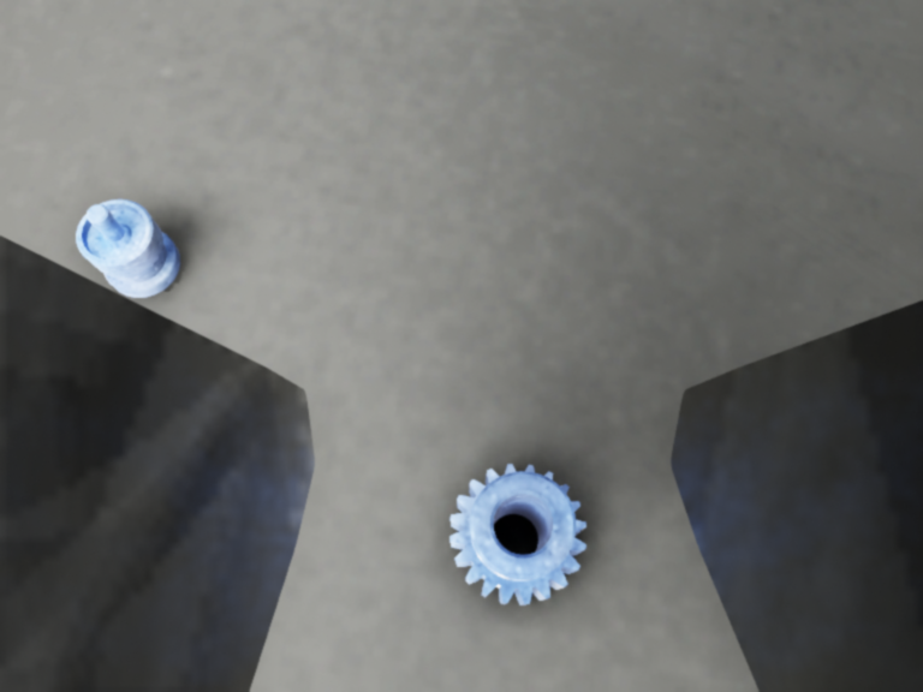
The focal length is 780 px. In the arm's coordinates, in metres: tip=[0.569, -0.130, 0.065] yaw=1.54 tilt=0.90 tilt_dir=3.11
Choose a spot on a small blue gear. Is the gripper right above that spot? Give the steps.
Small blue gear: at (488, 550)
Spot straight below the gripper: (482, 488)
Gap right in the image ≈ -0.001 m
Gap up in the image ≈ -0.012 m
Image right, in the arm's axes = (cos(yaw), sin(yaw)) = (cos(1.54), sin(1.54)) = (0.031, 1.000)
Image up, in the arm's axes = (-sin(yaw), cos(yaw)) = (-1.000, 0.031)
Move = gap right × image right + gap up × image up = -0.001 × (0.031, 1.000) + (-0.012) × (-1.000, 0.031) = (0.012, -0.001) m
New position = tip + move = (0.569, -0.130) + (0.012, -0.001) = (0.581, -0.131) m
Length of the move = √(0.012² + (-0.001)²) = 0.012 m
Lined up (within 0.02 m)? 0.012 < 0.02, so yes
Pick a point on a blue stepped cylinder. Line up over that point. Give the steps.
Blue stepped cylinder: at (138, 245)
Spot straight below the gripper: (482, 488)
Gap right in the image ≈ -0.062 m
Gap up in the image ≈ 0.041 m
Image right, in the arm's axes = (cos(yaw), sin(yaw)) = (cos(1.54), sin(1.54)) = (0.031, 1.000)
Image up, in the arm's axes = (-sin(yaw), cos(yaw)) = (-1.000, 0.031)
Move = gap right × image right + gap up × image up = -0.062 × (0.031, 1.000) + 0.041 × (-1.000, 0.031) = (-0.043, -0.061) m
New position = tip + move = (0.569, -0.130) + (-0.043, -0.061) = (0.526, -0.191) m
Length of the move = √((-0.043)² + (-0.061)²) = 0.075 m
Already lined up (within 0.02 m)? 0.075 ≥ 0.02, so no
